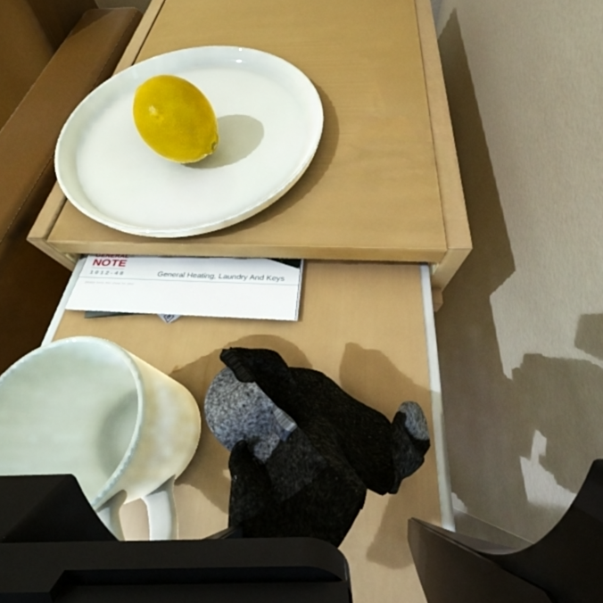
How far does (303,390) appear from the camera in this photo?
20.1 cm

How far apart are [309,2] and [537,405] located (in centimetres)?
57.6

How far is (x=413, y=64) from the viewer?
1.189 feet

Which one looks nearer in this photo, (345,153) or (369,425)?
(369,425)

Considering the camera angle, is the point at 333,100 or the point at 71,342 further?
the point at 333,100

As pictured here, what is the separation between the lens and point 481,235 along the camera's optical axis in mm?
456

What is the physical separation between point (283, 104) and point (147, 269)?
222 millimetres

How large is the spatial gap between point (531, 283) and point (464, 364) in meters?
0.202

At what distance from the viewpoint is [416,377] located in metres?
0.250

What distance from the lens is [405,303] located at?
0.278 meters

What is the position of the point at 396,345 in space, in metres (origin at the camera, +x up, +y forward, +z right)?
(-0.036, 0.263, 0.079)

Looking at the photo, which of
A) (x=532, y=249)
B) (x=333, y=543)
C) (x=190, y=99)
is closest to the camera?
(x=333, y=543)

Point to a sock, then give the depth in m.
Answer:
[284, 481], 0.138 m

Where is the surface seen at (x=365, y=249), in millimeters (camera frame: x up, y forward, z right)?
(44, 266, 54)

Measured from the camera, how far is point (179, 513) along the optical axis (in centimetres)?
22.5

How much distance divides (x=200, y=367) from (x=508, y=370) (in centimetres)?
34.8

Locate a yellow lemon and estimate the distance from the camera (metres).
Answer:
(172, 132), 0.264 metres

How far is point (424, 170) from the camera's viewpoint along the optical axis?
0.965 ft

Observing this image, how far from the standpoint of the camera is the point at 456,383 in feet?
1.735
